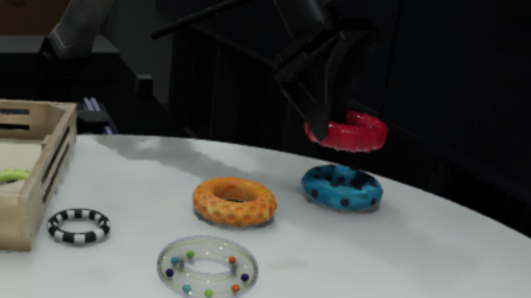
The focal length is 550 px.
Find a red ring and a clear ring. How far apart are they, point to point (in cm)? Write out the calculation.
Red ring: pixel (353, 132), depth ≈ 58.9 cm
Clear ring: pixel (182, 252), depth ≈ 44.1 cm
Difference in the image plane ≈ 18.4 cm
Depth difference = 58.9 - 44.1 = 14.8 cm
Distance = sqrt(difference in the image plane^2 + depth difference^2) = sqrt(18.4^2 + 14.8^2) = 23.6 cm
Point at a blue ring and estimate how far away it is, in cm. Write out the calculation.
Pixel: (346, 193)
Edge pixels: (301, 180), (381, 195)
Size in the image = sqrt((381 - 301)^2 + (195 - 180)^2) = 81 px
Actual size ≈ 9.6 cm
Distance from the camera = focal length * actual size / size in the image = 550 * 9.6 / 81 = 65.2 cm
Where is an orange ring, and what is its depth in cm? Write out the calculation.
Pixel: (216, 208)
Edge pixels: (192, 201), (276, 201)
Size in the image = 276 - 192 = 84 px
Actual size ≈ 8.6 cm
Distance from the camera = focal length * actual size / size in the image = 550 * 8.6 / 84 = 56.3 cm
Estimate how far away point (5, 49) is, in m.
1.332
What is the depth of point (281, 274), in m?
0.474
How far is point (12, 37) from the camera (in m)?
1.531
